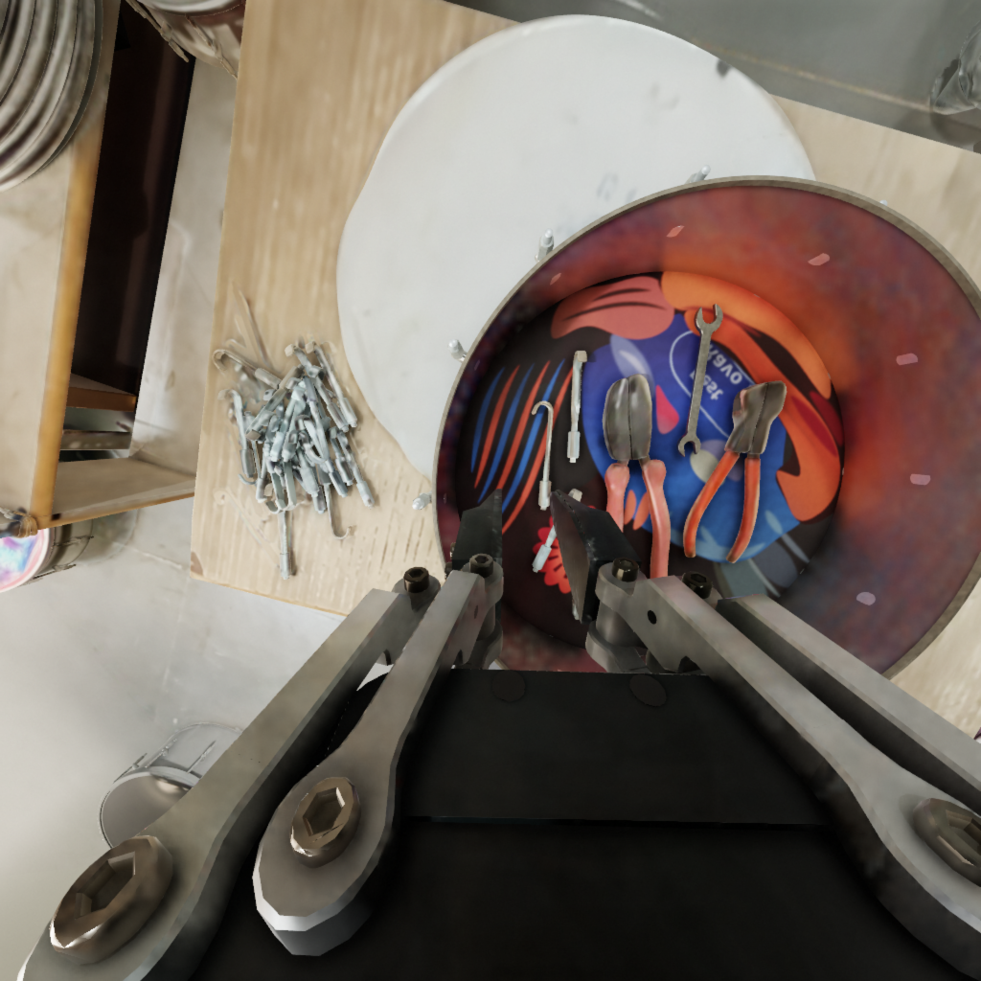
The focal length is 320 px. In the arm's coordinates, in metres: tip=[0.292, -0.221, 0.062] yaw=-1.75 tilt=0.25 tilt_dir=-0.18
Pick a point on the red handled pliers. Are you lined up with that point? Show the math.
Red handled pliers: at (621, 444)
Going straight down, the gripper lands at: (512, 470)
Error right in the picture: about 0.079 m
Error up in the picture: about 0.022 m
Picture right, in the arm's axes = (cos(yaw), sin(yaw)) = (cos(-1.75), sin(-1.75)) = (-0.178, -0.984)
Picture up, in the arm's axes = (-sin(yaw), cos(yaw)) = (0.984, -0.178)
Move = error right * picture right + error up * picture up = 0.079 * (-0.178, -0.984) + 0.022 * (0.984, -0.178) = (0.008, -0.082) m
New position = tip + move = (0.292, -0.221) + (0.008, -0.082) = (0.300, -0.303) m
Distance to move = sqrt(0.008^2 + (-0.082)^2) = 0.082 m
Lined up (within 0.02 m)? 0.082 >= 0.02, so no
